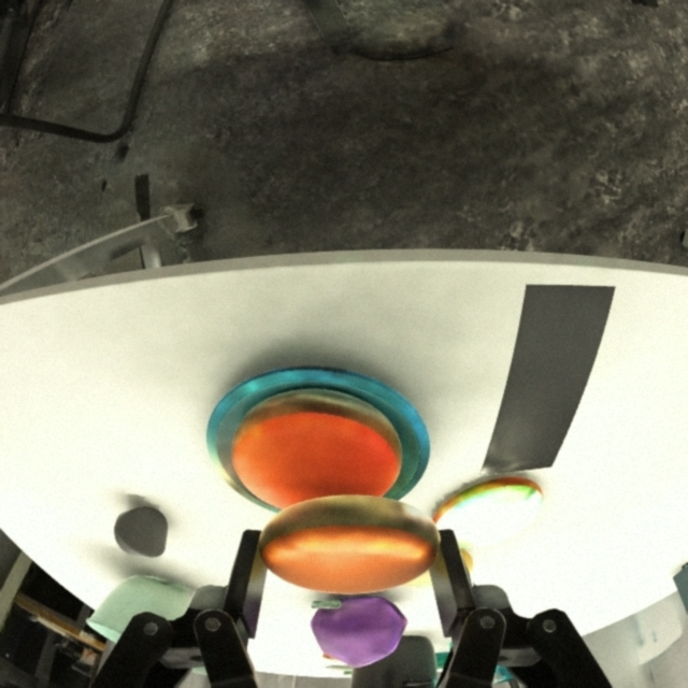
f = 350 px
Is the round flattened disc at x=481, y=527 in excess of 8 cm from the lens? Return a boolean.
True

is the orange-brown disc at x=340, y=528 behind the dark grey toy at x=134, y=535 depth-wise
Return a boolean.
False

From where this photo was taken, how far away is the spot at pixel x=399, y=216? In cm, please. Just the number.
85.2

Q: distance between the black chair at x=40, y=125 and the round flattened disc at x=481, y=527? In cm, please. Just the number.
89.7

